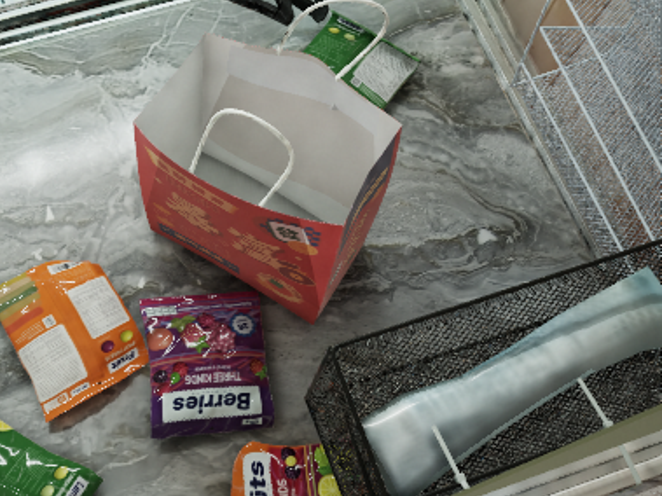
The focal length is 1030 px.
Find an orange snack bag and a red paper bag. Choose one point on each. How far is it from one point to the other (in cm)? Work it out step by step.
Orange snack bag: at (77, 334), depth ≈ 105.5 cm
Red paper bag: at (255, 145), depth ≈ 106.5 cm
Offset in the image plane ≈ 26.6 cm
Depth offset = 106.5 − 105.5 = 1.0 cm
Total distance = √(offset in the image plane² + depth offset²) = √(26.6² + 1.0²) = 26.6 cm
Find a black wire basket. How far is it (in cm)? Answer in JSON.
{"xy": [341, 467], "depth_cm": 75.8}
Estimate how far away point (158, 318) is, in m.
1.076
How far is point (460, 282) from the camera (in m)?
1.123
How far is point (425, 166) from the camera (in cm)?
118.2
